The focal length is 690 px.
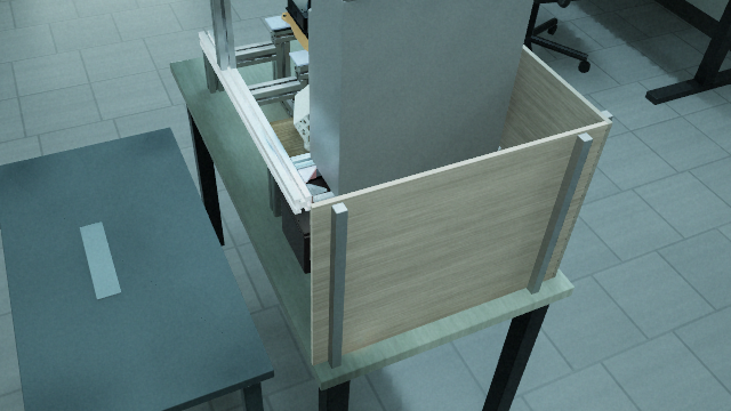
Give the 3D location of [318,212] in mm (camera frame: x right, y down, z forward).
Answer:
(-70, 11, 1018)

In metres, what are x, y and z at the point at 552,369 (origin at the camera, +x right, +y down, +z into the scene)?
(0.589, 0.517, 2.179)

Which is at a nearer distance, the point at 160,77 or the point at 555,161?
the point at 555,161

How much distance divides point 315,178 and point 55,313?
0.582 metres

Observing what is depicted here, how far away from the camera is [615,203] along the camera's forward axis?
2.748 metres

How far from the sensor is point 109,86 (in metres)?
3.146

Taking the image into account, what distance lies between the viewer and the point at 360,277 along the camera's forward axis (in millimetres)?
1173

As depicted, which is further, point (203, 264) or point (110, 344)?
point (203, 264)

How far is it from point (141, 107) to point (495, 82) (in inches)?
83.28

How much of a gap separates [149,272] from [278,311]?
89.4 centimetres

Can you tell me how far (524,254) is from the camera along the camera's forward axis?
136.0 cm

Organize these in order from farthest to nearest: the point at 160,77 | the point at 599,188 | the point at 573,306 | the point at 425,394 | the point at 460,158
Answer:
the point at 160,77, the point at 599,188, the point at 573,306, the point at 425,394, the point at 460,158

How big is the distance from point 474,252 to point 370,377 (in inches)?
38.35

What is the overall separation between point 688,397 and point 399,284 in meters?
1.367

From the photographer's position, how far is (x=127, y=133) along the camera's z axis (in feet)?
9.557

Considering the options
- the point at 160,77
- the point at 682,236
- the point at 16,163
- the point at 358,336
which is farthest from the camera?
the point at 160,77

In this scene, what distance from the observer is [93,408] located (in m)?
1.209

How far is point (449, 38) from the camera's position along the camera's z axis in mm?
1212

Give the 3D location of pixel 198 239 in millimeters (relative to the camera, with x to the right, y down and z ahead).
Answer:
(-365, 73, 1507)

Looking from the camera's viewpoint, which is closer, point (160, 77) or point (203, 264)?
point (203, 264)

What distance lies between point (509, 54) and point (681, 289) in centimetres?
153.3

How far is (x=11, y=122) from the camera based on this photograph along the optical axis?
9.592 feet

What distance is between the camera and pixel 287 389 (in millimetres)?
2080
